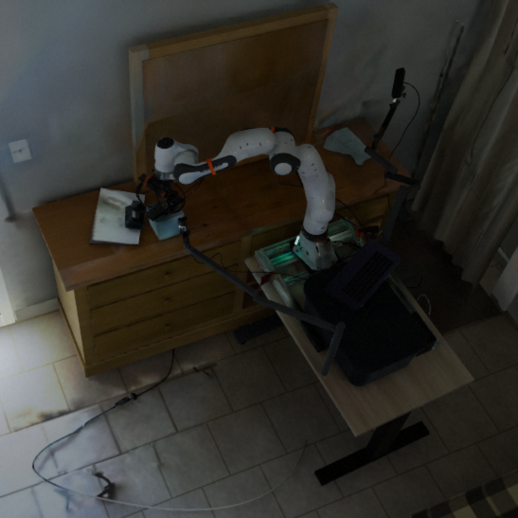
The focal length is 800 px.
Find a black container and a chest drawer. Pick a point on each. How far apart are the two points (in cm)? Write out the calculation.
Black container: at (384, 317), depth ≈ 336.9 cm
Chest drawer: at (103, 341), depth ≈ 393.3 cm
Offset across the image ≈ 127.2 cm
Depth offset = 393.3 - 336.9 = 56.4 cm
Total distance = √(offset across the image² + depth offset²) = √(127.2² + 56.4²) = 139.1 cm
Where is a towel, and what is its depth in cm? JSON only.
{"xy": [353, 143], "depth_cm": 402.7}
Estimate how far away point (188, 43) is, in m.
3.180
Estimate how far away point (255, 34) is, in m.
3.284
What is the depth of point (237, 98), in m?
3.532
